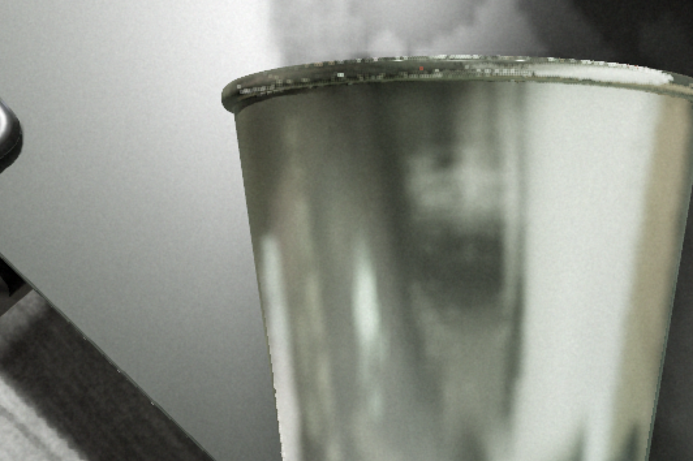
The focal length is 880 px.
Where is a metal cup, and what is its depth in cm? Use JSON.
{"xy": [536, 305], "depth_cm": 9.8}
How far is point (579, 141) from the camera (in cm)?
9.8
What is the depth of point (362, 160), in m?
0.10
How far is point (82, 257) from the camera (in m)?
0.16
